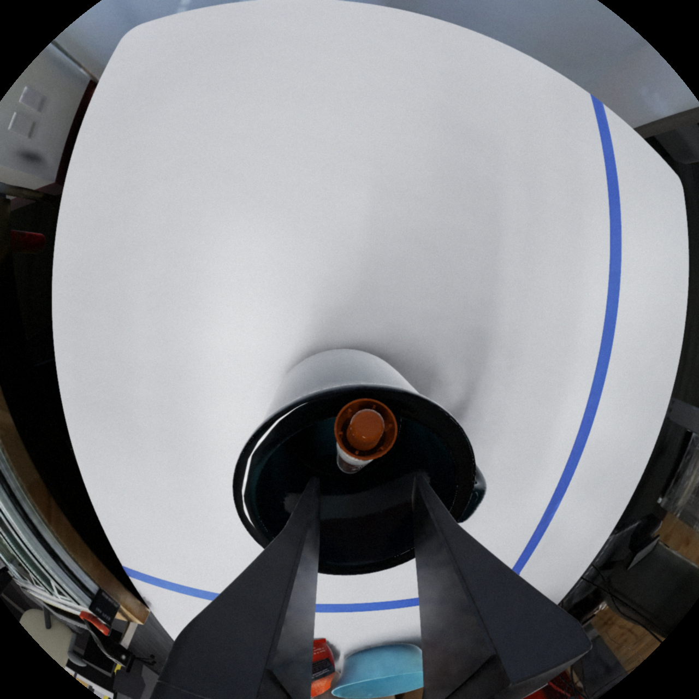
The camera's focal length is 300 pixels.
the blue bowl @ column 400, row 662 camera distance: 24.5 cm
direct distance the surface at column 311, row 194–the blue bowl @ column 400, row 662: 55.6 cm
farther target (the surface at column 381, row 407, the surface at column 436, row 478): The surface at column 436, row 478
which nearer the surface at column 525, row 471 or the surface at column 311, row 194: The surface at column 311, row 194
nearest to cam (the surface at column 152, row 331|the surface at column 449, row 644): The surface at column 449, row 644
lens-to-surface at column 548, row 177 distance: 17.7 cm
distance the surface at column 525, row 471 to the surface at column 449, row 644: 23.7 cm
